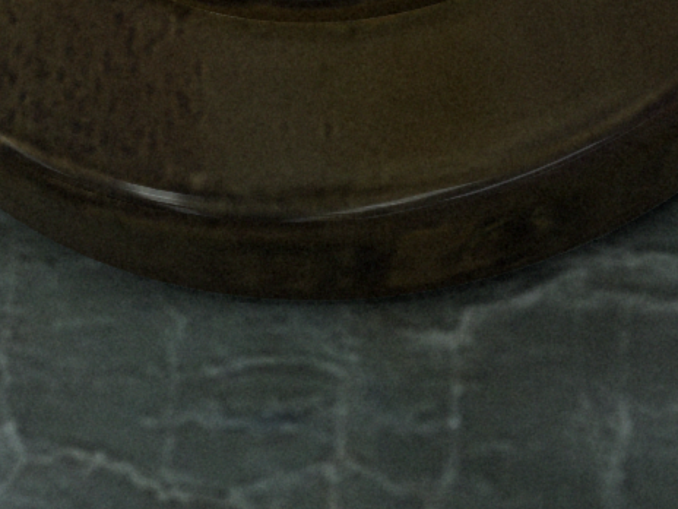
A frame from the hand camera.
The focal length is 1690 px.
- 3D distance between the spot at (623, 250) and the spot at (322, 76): 4.7 centimeters
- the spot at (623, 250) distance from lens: 22.9 centimeters
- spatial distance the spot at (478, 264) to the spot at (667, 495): 3.9 centimeters
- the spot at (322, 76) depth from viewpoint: 22.3 centimeters
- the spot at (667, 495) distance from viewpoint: 20.9 centimeters
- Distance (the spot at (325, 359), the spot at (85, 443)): 3.3 centimeters
